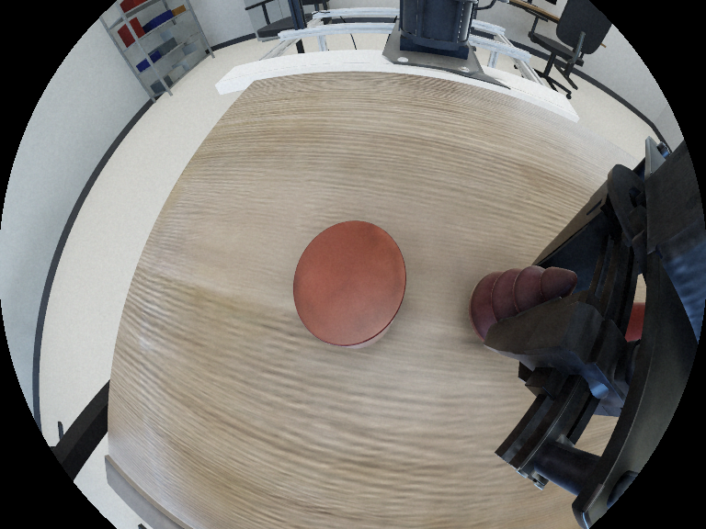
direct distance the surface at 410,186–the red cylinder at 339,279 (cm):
8.5
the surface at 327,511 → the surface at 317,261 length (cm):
12.2
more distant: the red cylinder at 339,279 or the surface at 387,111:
surface at 387,111
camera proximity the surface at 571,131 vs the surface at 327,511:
surface at 327,511
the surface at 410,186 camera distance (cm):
13.4
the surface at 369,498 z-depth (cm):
7.7
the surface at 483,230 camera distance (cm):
12.0
